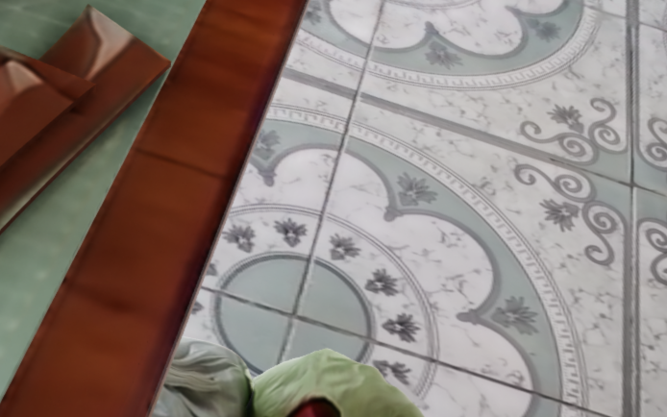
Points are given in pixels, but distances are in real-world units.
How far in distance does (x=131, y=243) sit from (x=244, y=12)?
0.446 ft

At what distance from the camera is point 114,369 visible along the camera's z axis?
31.8 centimetres

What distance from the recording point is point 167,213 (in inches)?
14.32

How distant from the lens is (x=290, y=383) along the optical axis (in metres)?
1.109

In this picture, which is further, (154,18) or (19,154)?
(154,18)

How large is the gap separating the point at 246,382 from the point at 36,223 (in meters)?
0.835

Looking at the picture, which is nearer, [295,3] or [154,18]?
[154,18]

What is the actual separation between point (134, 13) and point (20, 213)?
0.377 feet

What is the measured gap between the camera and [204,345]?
46.88 inches

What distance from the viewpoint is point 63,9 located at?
41.6 cm

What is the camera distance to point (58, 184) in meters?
0.357

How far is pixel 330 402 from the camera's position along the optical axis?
1.110 m

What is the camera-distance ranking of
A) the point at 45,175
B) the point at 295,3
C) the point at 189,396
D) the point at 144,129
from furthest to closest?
the point at 189,396 > the point at 295,3 > the point at 144,129 > the point at 45,175

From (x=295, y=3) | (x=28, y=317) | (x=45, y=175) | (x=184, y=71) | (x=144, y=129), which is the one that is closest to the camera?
(x=28, y=317)

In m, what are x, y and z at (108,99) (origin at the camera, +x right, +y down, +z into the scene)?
(-0.080, -0.039, 0.382)

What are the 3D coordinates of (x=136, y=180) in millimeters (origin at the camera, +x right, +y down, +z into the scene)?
(-67, -10, 370)

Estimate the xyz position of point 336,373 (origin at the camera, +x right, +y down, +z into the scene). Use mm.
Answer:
(3, 168, 1102)

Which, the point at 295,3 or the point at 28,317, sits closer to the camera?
the point at 28,317

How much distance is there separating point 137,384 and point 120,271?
4.2 cm

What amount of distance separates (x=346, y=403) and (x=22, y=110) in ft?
2.561

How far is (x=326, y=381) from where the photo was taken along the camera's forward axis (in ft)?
3.615

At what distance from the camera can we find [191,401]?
1091 mm

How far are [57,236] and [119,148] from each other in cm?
4.6
